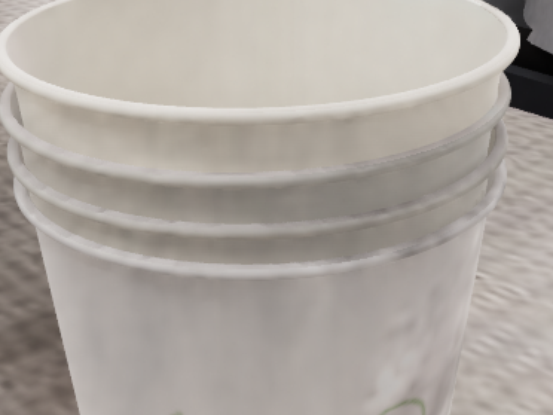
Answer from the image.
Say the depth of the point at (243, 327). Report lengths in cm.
12.7
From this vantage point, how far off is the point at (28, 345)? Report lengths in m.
0.265
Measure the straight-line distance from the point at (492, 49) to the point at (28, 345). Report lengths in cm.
16.0
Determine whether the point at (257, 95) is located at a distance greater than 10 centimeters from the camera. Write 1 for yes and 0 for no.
1
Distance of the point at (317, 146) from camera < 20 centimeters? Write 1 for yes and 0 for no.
1
